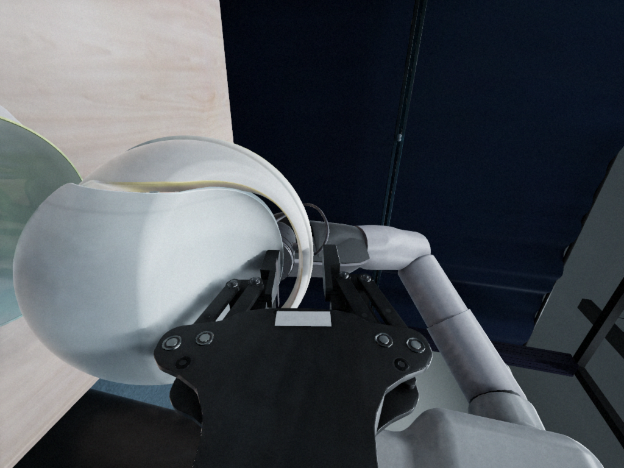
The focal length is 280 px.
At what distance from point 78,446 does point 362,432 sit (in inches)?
19.35

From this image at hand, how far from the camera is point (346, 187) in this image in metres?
1.649

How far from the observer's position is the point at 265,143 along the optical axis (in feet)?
5.354

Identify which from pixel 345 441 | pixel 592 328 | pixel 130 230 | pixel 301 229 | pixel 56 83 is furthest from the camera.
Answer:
pixel 592 328

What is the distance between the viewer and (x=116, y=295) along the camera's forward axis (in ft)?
0.321

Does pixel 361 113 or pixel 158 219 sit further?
pixel 361 113

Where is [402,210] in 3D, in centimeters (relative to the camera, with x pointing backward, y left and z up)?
(-164.5, -52.5, 13.6)

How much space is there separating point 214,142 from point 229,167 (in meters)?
0.031

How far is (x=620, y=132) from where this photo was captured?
126.3cm

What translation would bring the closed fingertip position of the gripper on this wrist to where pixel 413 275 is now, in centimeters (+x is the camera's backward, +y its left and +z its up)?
(-40.8, -21.0, -6.9)

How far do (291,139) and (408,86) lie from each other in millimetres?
684

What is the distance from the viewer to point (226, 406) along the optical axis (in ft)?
0.247

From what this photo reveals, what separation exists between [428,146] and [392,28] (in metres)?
0.557

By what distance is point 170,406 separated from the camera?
61.93 inches

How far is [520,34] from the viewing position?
119.9 centimetres

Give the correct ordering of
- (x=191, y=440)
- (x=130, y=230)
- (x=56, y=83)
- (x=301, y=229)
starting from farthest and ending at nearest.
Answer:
(x=191, y=440) → (x=56, y=83) → (x=301, y=229) → (x=130, y=230)

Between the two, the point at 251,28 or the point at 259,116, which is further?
the point at 259,116

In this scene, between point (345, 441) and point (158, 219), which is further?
point (158, 219)

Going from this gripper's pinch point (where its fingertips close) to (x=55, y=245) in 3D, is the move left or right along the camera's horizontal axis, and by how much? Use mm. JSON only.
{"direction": "left", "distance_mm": 84}

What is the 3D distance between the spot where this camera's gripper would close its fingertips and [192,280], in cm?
6.0

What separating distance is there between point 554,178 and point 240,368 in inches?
72.64

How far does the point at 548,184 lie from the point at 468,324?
1.371 meters

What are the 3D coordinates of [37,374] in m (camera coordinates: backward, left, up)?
(-0.325, 0.315, -0.161)

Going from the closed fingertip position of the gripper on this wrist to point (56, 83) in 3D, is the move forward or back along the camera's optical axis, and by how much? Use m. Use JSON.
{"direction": "forward", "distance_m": 0.148}

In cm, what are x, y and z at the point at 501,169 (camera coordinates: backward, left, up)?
(-145.0, -96.8, 32.9)

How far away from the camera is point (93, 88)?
1.145ft

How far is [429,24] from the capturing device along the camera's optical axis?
1.206m
